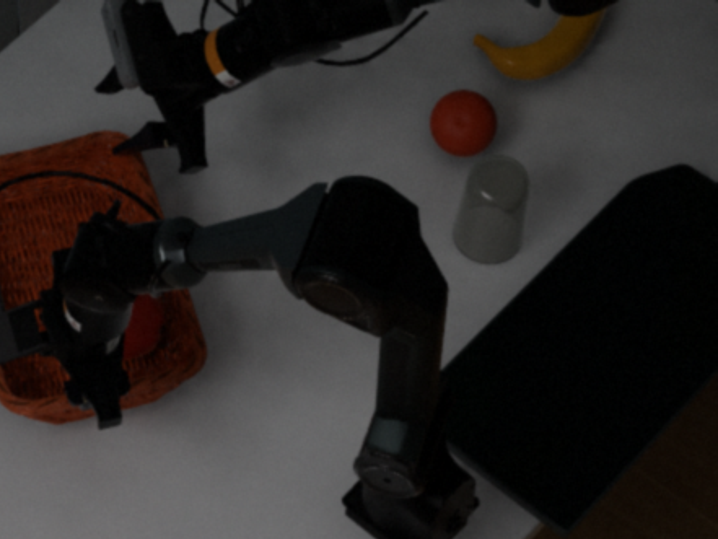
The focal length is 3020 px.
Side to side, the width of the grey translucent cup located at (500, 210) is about six centimetres.
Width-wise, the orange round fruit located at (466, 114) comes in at six centimetres.
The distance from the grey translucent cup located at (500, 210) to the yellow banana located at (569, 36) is twenty-six centimetres.
